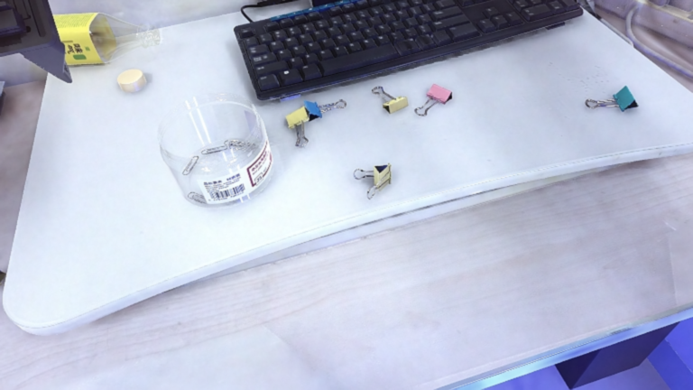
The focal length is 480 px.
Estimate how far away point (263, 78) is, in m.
0.572
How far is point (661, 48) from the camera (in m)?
0.702
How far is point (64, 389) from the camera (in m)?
0.425
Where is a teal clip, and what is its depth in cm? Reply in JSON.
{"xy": [625, 103], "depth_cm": 52.2}
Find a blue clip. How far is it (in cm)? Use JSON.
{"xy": [312, 114], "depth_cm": 54.6}
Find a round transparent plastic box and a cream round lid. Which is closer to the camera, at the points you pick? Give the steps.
Round transparent plastic box: pixel (246, 162), depth ≈ 44.5 cm
Cream round lid: pixel (137, 78), depth ≈ 60.7 cm
Depths: 44.5 < 60.7
Answer: round transparent plastic box
